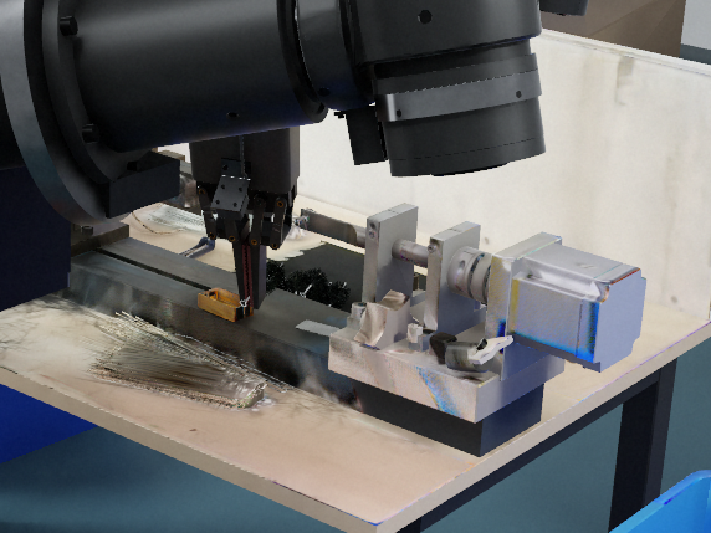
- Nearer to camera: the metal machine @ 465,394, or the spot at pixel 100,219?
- It's the spot at pixel 100,219.
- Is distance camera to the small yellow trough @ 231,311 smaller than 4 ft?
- No
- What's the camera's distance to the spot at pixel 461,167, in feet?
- Depth: 3.0 ft.
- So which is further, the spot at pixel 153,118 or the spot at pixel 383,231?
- Probably the spot at pixel 383,231.
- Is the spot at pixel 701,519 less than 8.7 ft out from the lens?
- Yes
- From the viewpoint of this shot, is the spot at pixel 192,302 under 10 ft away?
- Yes
